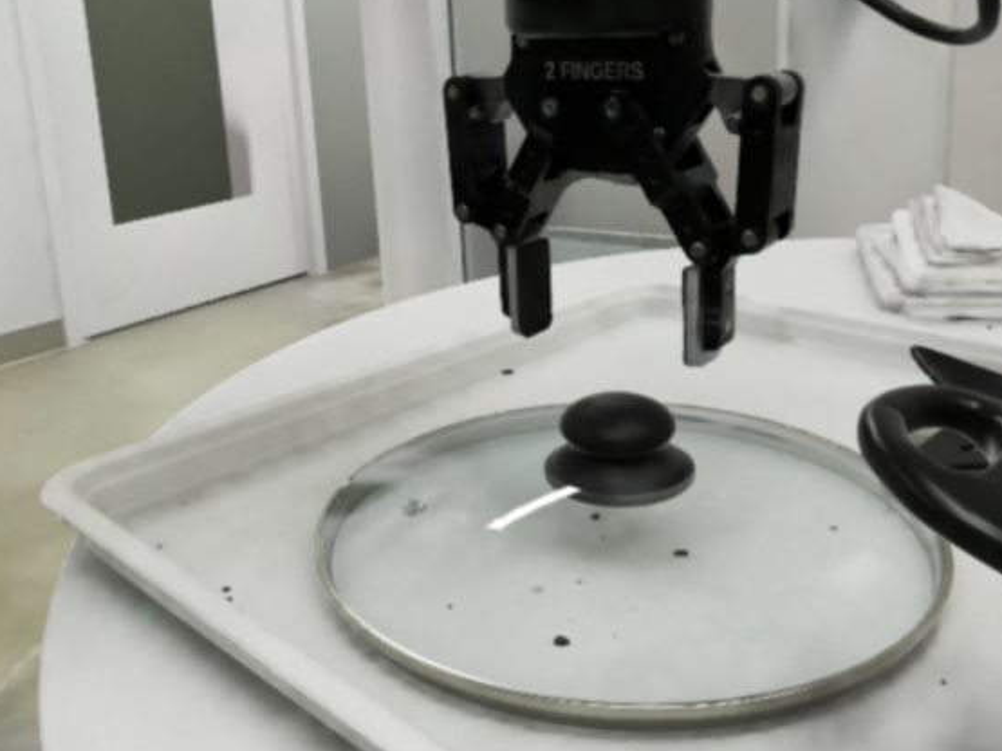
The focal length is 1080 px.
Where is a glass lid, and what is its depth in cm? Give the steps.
Position in the image: (450, 542)
Edges: (314, 561), (952, 561)
Size in pixels = 952 - 314 = 638 px
Real size ≈ 23.4 cm
Depth = focal length × real size / size in pixels = 1080 × 23.4 / 638 = 39.6 cm
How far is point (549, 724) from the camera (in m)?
0.33
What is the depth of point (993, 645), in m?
0.36
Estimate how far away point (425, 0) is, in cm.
157.3
